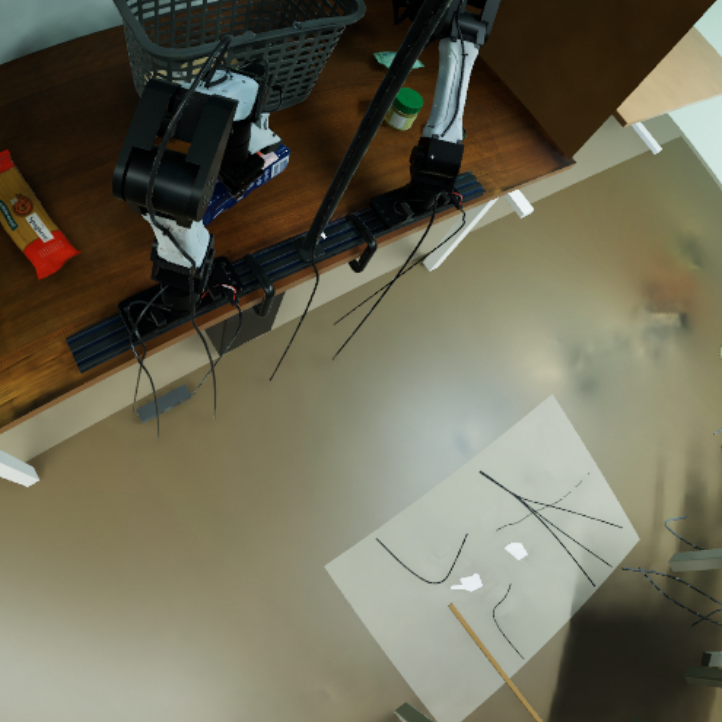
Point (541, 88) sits 49 in from the camera.
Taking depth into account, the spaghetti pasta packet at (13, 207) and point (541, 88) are 50 in apart.
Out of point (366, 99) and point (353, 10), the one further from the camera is point (366, 99).
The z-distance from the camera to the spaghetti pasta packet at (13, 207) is 31 in.
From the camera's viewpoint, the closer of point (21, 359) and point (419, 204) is point (21, 359).
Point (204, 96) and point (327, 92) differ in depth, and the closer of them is point (204, 96).
